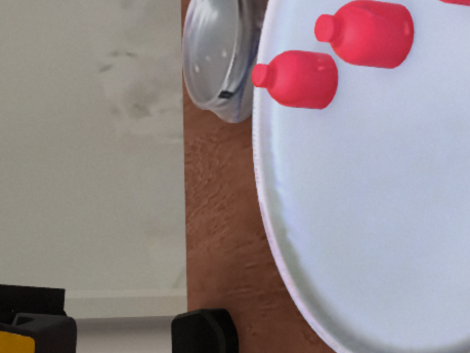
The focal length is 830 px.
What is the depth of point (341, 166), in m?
0.397
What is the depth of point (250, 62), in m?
0.489
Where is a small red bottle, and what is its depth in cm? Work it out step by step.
Position in the image: (301, 80)
Opposite edges: (251, 75), (337, 81)
Size in pixels = √((337 - 251)² + (81 - 75)²) = 86 px
Actual size ≈ 4.1 cm
Depth = focal length × actual size / size in pixels = 830 × 4.1 / 86 = 39.6 cm
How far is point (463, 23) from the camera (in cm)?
32.2
